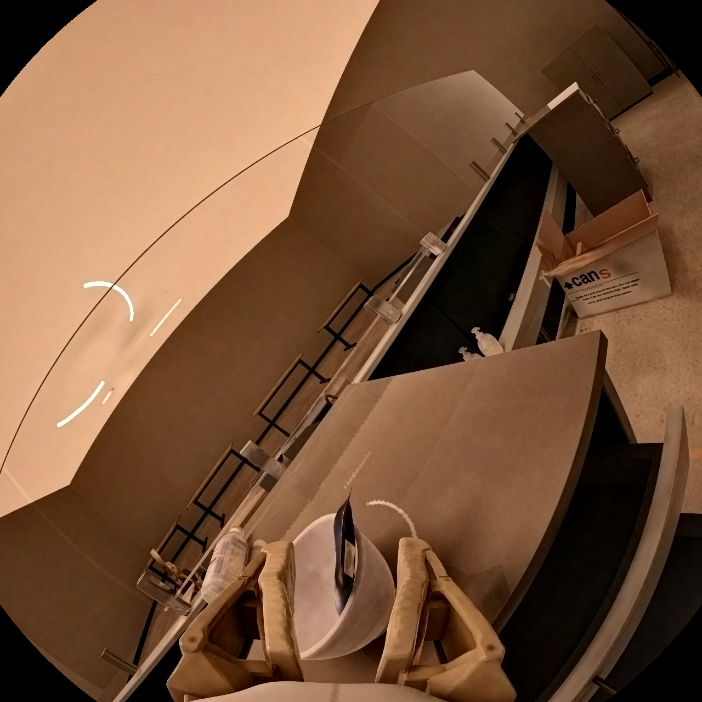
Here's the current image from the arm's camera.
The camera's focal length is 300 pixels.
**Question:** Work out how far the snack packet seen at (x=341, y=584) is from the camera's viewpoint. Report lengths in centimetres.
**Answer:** about 12.4 cm

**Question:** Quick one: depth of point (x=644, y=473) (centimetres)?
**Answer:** about 19.7 cm

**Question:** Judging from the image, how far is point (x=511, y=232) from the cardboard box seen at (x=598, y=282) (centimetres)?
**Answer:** about 48.7 cm

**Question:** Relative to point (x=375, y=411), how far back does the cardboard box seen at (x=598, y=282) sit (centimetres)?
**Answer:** about 49.5 cm

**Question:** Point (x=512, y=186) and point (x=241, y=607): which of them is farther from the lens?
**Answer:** point (x=512, y=186)

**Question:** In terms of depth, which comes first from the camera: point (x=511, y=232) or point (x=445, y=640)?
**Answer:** point (x=445, y=640)

